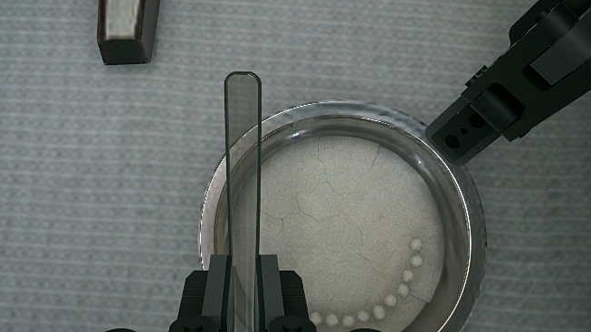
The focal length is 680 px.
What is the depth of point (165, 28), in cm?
38.4
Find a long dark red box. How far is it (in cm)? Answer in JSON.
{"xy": [125, 32], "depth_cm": 35.2}
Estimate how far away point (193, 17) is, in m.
0.39
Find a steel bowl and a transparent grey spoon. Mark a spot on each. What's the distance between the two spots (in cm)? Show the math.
Steel bowl: at (460, 232), depth ≈ 33.0 cm
Transparent grey spoon: at (238, 209), depth ≈ 20.3 cm
Difference in the image plane ≈ 10.9 cm
Depth difference = 33.0 − 20.3 = 12.7 cm
Total distance = √(difference in the image plane² + depth difference²) = √(10.9² + 12.7²) = 16.7 cm
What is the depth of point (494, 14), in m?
0.38
